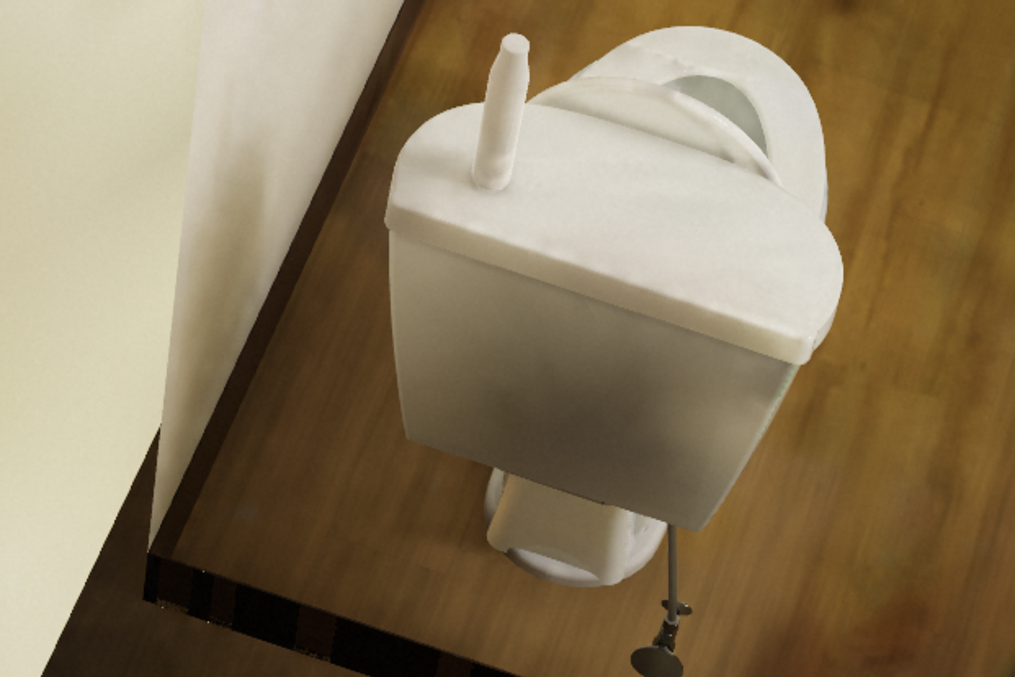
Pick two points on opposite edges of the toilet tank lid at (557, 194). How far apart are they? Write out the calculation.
Real size ≈ 47.6 cm
Edges: (405, 144), (841, 288)
Size in pixels = √((841 - 405)² + (288 - 144)²) = 459 px
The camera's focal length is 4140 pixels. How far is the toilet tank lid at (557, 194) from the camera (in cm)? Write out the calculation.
Distance from the camera = focal length × real size / size in pixels = 4140 × 47.6 / 459 = 429.3 cm
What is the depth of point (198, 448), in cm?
486.8
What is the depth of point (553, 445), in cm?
447.3
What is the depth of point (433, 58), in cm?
542.9
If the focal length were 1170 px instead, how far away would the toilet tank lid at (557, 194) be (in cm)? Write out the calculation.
Distance from the camera = focal length × real size / size in pixels = 1170 × 47.6 / 459 = 121.3 cm
